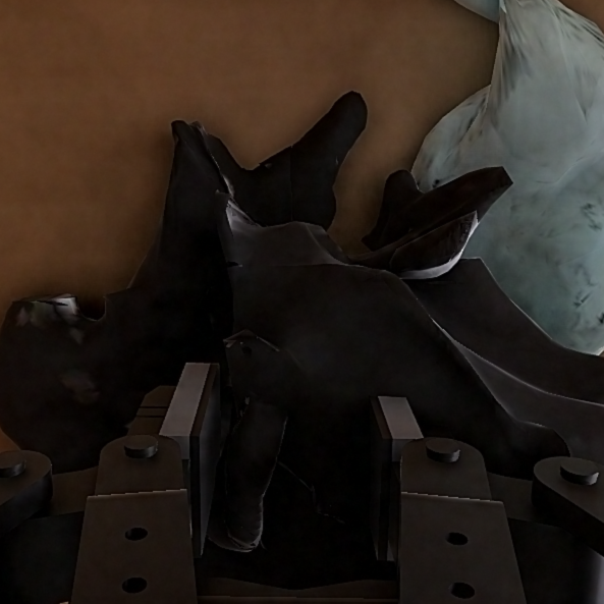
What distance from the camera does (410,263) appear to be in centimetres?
15.9

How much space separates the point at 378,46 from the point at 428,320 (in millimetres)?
93

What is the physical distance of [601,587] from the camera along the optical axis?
109 mm

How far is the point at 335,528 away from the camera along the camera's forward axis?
0.141m

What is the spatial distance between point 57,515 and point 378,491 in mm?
52

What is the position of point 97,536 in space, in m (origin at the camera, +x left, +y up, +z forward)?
(0.023, -0.026, 0.083)

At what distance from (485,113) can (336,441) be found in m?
0.094

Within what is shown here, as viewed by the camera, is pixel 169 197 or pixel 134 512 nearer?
pixel 134 512

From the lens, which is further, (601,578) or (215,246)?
(215,246)

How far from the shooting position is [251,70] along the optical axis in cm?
20.0

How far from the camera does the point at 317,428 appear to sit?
0.139 metres

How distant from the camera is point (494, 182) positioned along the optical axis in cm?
16.2

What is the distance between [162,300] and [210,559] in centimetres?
5.9

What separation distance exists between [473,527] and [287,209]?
124mm

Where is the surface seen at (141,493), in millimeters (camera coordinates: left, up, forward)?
(20, -23, 93)

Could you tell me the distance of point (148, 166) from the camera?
203 mm

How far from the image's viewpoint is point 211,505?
5.83 inches

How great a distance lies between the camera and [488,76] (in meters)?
0.202

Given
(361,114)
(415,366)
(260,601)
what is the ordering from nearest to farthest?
1. (260,601)
2. (415,366)
3. (361,114)

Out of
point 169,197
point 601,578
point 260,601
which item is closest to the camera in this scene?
point 260,601

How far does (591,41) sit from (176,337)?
0.420ft

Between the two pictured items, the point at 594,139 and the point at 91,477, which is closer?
the point at 91,477

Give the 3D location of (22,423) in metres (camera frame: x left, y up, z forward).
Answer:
(0.069, -0.030, 0.184)
